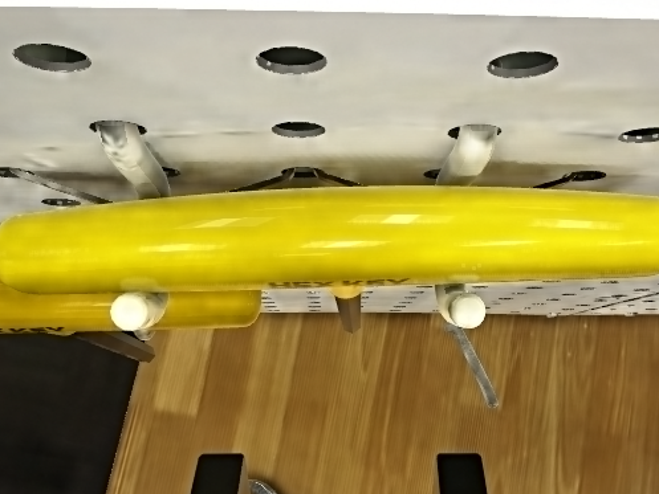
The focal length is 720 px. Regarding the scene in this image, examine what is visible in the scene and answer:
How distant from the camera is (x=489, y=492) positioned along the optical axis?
453 millimetres

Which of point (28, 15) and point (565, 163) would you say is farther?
point (565, 163)

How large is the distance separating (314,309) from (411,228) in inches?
13.62

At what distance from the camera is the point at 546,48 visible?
2.86 inches

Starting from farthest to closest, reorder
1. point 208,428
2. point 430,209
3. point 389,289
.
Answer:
point 208,428, point 389,289, point 430,209

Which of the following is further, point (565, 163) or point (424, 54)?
point (565, 163)

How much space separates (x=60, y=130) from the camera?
102mm

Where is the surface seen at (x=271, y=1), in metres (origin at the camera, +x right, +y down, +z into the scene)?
(-0.005, -0.022, 0.065)

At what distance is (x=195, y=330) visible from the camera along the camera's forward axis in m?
0.47

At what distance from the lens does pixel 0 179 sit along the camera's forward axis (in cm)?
13.1

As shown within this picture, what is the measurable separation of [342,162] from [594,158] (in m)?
0.04

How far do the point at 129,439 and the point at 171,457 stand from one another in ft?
0.09

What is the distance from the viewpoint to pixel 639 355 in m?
0.47

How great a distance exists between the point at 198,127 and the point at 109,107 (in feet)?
0.04

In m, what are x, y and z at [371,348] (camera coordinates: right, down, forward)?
(0.027, 0.065, 0.464)

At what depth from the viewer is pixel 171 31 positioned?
0.07 metres

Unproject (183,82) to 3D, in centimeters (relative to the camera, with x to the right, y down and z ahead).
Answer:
(-1.7, -1.9, 8.4)

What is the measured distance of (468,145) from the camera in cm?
10.1

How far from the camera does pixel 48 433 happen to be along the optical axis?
1173 millimetres

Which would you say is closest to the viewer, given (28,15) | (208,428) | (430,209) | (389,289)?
(28,15)

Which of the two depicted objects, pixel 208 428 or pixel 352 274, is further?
pixel 208 428

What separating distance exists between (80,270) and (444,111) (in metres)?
0.06
